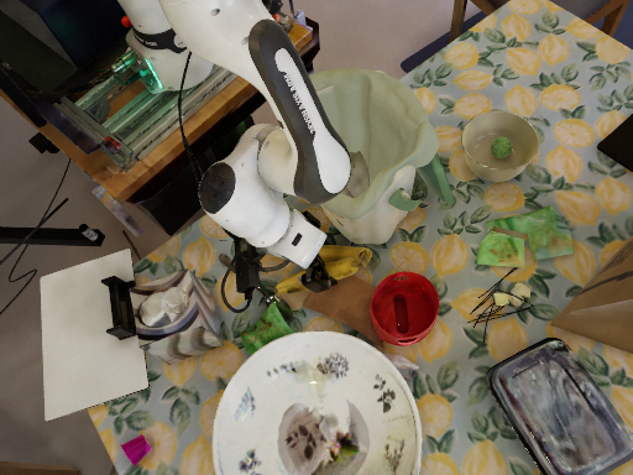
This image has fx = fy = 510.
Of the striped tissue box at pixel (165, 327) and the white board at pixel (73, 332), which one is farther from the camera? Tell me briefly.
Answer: Looks like the white board.
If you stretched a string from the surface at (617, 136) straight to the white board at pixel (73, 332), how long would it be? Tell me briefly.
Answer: 1154 mm
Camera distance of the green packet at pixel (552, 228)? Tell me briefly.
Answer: 960 mm, roughly.
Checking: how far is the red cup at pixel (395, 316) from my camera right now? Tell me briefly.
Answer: About 920 mm.
